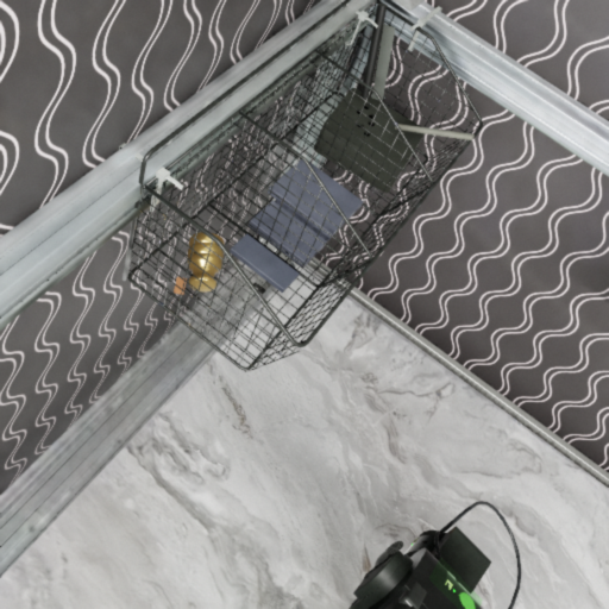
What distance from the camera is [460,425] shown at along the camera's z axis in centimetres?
92.8

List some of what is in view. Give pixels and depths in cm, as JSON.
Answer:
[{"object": "blue grey rectangular slab", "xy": [258, 259], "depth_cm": 62.0}, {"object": "black wire basket", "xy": [164, 171], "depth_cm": 49.4}]

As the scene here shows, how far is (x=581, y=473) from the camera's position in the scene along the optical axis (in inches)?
36.95

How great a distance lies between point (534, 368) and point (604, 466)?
17.4 cm

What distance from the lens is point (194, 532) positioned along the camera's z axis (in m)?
0.766

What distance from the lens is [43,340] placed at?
0.603 metres

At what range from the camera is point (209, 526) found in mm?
774

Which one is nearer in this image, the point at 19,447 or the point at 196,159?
the point at 196,159

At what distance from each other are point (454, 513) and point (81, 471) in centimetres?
42.6

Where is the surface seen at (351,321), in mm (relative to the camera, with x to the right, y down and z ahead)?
(62, 23, 969)

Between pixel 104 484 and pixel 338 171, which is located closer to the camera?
pixel 104 484

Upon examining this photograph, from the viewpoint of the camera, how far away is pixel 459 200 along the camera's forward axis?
2.787 feet

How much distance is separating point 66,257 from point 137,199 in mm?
67

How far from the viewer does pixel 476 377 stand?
0.995m

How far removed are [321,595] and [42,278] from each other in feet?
1.581

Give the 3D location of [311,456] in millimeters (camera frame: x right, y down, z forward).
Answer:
(8, 175, 849)

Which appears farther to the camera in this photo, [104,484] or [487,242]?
[487,242]

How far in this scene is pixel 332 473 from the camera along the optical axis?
0.844 metres
